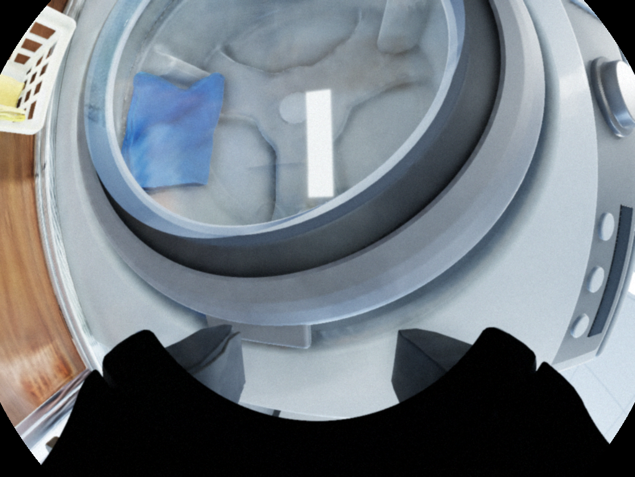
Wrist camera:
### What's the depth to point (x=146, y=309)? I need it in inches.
4.4 in

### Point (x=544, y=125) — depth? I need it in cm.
6.1 cm

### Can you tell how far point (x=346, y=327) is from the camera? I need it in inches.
3.9 in

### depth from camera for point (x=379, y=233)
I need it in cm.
7.5 cm

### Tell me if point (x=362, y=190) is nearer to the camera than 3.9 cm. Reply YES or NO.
NO

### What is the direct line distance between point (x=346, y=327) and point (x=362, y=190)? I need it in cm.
5.7 cm

